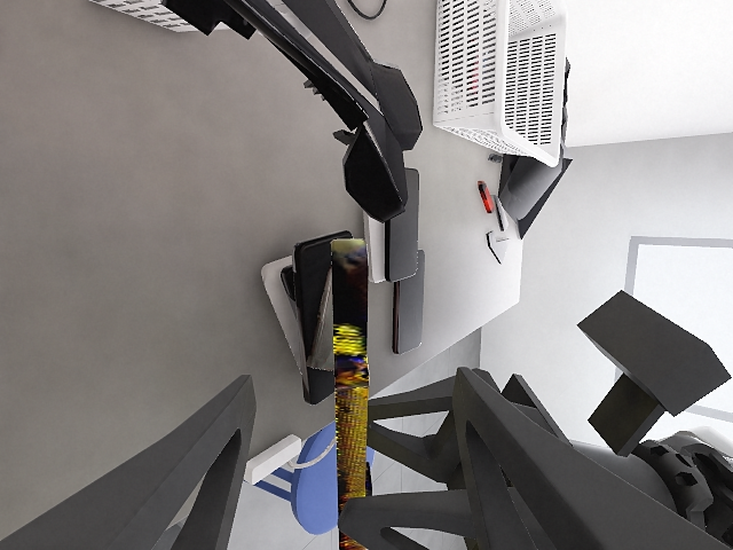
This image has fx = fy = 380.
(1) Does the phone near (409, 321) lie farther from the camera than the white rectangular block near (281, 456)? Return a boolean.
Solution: True
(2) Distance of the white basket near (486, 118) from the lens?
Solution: 53.3 centimetres.
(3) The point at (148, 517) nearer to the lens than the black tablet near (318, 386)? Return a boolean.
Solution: True
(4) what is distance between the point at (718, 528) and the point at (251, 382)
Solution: 24.1 centimetres.
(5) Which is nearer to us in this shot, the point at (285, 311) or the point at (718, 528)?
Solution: The point at (718, 528).
